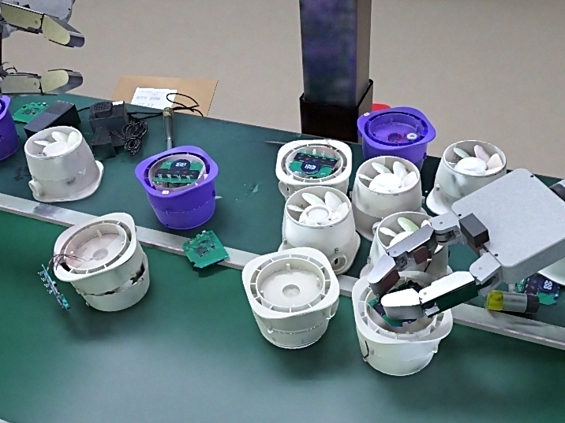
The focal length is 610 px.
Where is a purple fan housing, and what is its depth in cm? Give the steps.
Location: (410, 139)
Endpoints: (357, 130), (434, 137)
Size in the image = √((434 - 357)² + (137 - 130)²) = 77 px
Physical size ≈ 15.9 cm
Depth = focal length · physical size / size in the image = 610 · 15.9 / 77 = 126.0 cm
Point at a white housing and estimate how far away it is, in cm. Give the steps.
Location: (51, 168)
Endpoints: (60, 126), (69, 200)
Size in the image = √((69 - 60)² + (200 - 126)²) = 75 px
Physical size ≈ 16.1 cm
Depth = focal length · physical size / size in the image = 610 · 16.1 / 75 = 130.9 cm
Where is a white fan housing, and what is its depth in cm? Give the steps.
Location: (114, 248)
Endpoints: (78, 223), (107, 311)
Size in the image = √((107 - 78)² + (311 - 223)²) = 93 px
Physical size ≈ 16.0 cm
Depth = focal length · physical size / size in the image = 610 · 16.0 / 93 = 104.9 cm
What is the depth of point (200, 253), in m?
1.108
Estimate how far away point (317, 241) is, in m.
1.018
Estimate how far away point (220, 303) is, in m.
1.045
